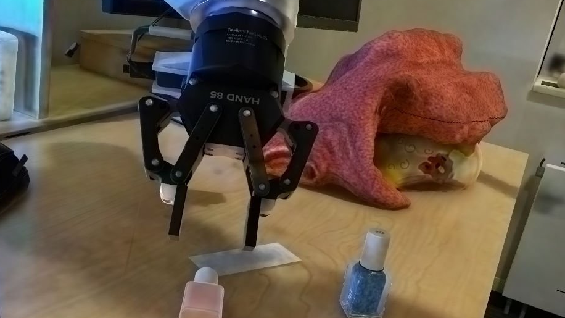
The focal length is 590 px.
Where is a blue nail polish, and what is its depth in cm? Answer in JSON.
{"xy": [366, 299], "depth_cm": 44.2}
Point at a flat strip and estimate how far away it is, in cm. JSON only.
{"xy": [264, 254], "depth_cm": 51.9}
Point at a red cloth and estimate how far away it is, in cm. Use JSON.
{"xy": [346, 106], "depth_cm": 67.8}
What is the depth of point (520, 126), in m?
1.94
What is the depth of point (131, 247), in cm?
49.8
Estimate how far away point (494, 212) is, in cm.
73.9
